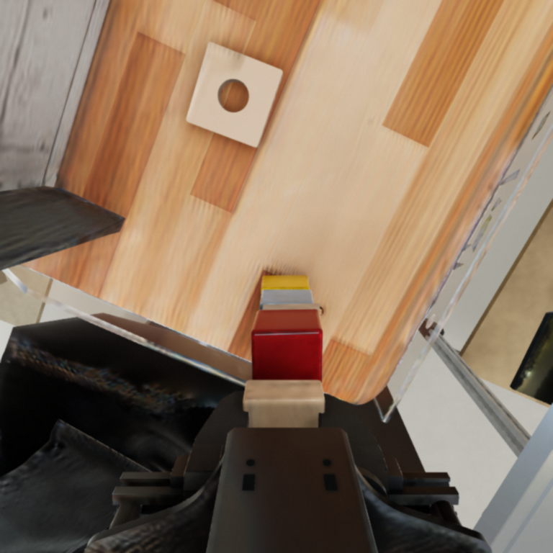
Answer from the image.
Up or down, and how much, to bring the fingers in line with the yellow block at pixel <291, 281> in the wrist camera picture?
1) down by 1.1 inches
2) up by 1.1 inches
2
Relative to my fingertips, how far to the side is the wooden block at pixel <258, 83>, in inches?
left by 0.5 inches
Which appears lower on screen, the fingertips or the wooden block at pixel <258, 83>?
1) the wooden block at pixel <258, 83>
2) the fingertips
2
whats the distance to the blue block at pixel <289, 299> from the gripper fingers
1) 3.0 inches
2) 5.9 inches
1
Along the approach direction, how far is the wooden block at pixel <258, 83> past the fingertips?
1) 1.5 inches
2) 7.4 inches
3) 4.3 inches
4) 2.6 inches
3
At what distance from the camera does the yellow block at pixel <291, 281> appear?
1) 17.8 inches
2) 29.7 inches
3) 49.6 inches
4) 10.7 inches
4
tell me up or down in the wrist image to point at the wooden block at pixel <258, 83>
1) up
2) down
1
